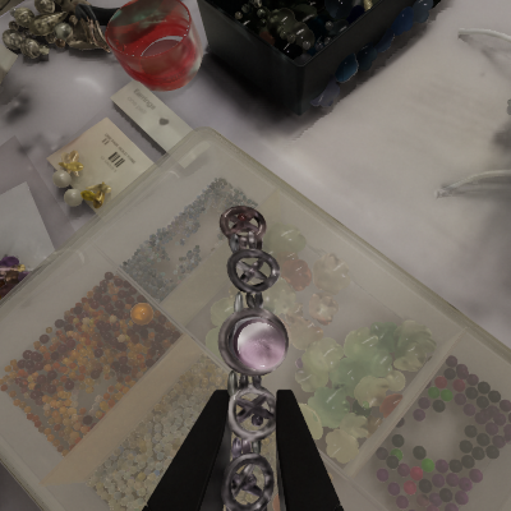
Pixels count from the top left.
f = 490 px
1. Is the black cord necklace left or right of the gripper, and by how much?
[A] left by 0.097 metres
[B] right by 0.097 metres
A
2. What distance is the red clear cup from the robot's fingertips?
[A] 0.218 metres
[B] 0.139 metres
A
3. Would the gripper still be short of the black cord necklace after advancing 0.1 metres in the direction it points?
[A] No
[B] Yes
B
